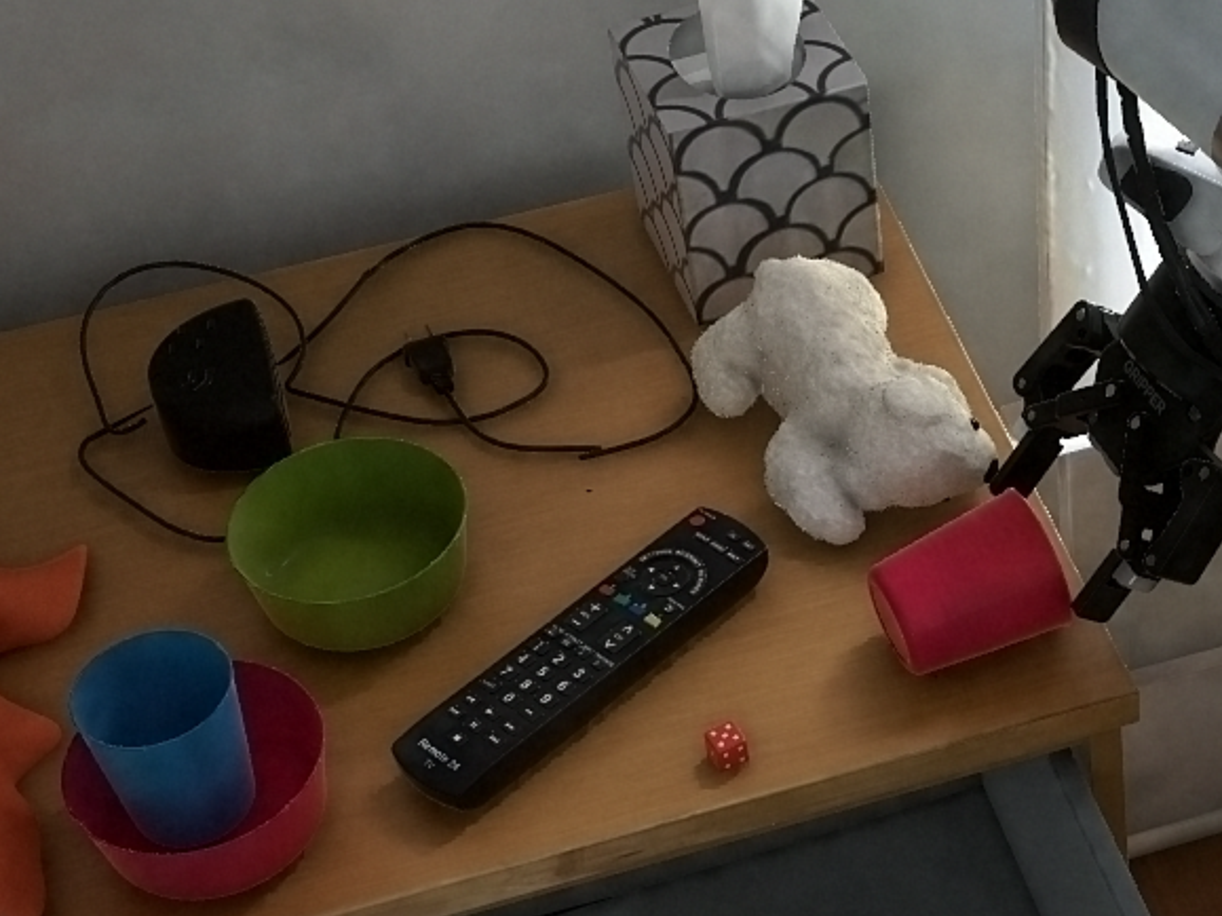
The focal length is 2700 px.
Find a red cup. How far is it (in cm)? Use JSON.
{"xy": [919, 592], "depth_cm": 126.6}
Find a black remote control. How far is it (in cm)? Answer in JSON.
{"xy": [556, 687], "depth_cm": 127.4}
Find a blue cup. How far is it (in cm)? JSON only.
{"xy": [165, 754], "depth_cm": 118.8}
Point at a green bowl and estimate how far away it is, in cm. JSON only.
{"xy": [378, 518], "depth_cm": 139.2}
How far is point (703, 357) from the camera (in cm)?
141.0
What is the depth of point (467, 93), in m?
1.563
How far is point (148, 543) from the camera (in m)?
1.390
